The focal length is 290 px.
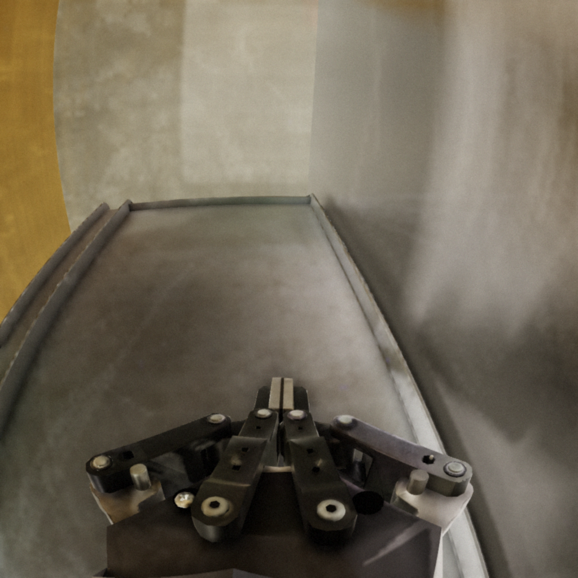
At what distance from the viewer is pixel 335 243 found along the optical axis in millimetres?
295

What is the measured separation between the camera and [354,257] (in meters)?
0.288

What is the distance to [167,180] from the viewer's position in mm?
476

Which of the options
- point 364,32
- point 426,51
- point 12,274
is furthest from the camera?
point 12,274

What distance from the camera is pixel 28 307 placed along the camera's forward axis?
0.621 ft

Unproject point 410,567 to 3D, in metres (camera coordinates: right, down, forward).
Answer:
(0.025, 0.059, 0.037)

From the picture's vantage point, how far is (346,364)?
18.2 cm

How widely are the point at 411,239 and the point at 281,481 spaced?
16.2 cm

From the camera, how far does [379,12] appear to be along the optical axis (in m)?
0.158

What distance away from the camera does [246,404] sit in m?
0.155

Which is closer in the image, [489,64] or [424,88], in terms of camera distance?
[489,64]

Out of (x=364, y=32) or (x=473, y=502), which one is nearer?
(x=473, y=502)

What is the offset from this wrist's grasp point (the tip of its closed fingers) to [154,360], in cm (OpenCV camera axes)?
(-8.6, -1.0, 2.0)

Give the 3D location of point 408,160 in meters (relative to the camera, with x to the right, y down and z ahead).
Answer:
(0.081, -0.087, 0.171)

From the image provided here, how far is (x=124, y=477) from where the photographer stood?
0.215ft

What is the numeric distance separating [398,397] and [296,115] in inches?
18.60

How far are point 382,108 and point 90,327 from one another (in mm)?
291

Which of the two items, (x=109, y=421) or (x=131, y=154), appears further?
(x=131, y=154)

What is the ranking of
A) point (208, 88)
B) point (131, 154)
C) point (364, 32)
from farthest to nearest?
point (131, 154) > point (208, 88) > point (364, 32)

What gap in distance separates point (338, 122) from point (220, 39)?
11.42 inches

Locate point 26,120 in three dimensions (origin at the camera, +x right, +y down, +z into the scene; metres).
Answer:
(-0.421, -0.270, 0.268)

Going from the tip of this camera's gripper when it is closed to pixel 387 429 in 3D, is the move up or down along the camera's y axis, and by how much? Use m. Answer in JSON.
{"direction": "down", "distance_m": 0.023}

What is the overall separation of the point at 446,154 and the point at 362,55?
0.564 feet

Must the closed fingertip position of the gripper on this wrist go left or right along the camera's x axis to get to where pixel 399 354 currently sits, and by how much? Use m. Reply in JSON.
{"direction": "right", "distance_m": 0.073}

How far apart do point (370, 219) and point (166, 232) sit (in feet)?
0.740

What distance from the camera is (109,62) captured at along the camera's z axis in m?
0.331

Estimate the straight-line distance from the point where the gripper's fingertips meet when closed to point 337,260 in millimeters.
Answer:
164
